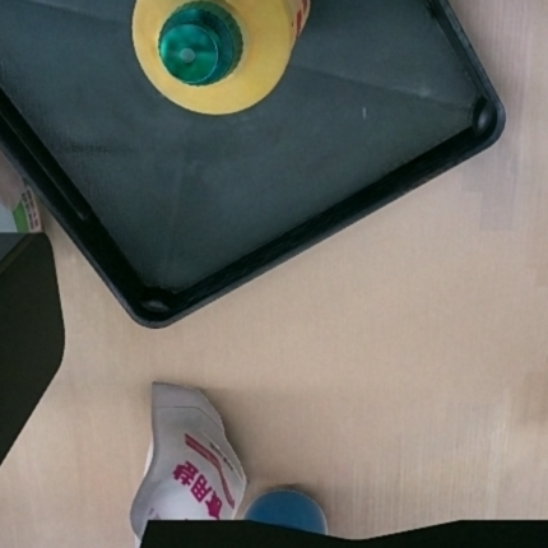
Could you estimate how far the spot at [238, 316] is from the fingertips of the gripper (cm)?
The spot at [238, 316] is 44.4 cm away.
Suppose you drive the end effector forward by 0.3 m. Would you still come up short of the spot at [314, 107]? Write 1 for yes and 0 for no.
1
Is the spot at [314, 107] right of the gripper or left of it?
Left for the spot at [314, 107].
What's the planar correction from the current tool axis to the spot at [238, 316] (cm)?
Move the gripper 6.7 cm left and 21.2 cm down.
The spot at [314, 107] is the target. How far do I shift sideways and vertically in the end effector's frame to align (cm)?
The in-plane displacement from the gripper axis to the spot at [314, 107] amounts to 1.1 cm left and 5.8 cm down.
